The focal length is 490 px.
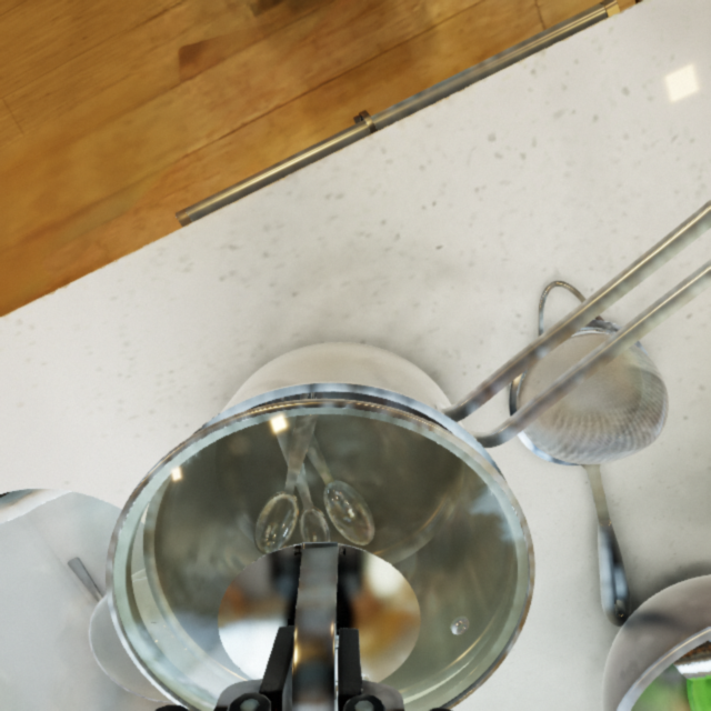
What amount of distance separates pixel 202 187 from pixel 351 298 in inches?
38.99

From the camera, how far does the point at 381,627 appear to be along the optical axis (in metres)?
0.179

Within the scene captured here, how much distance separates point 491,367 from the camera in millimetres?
306

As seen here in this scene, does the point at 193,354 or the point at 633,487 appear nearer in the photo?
the point at 193,354

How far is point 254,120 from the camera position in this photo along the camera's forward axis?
110.6 centimetres

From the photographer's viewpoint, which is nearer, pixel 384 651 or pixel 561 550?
pixel 384 651

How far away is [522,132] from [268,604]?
265 mm

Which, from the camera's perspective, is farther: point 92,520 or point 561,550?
point 92,520

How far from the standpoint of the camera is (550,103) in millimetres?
266

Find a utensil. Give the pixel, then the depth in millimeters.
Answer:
(78,571), 594 millimeters

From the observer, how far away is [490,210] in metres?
0.281

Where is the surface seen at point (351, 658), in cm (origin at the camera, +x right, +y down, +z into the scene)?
(-0.1, 9.6, 15.4)

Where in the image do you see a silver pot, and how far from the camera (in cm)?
(396, 380), 23.4 cm

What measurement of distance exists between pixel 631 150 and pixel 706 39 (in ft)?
0.207

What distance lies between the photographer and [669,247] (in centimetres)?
17.4

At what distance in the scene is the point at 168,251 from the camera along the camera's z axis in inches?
11.34

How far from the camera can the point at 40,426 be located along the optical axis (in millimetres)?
318

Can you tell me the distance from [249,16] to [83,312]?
103.6 cm

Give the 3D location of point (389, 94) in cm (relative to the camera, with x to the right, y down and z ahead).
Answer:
(7.6, -58.6, 109.1)
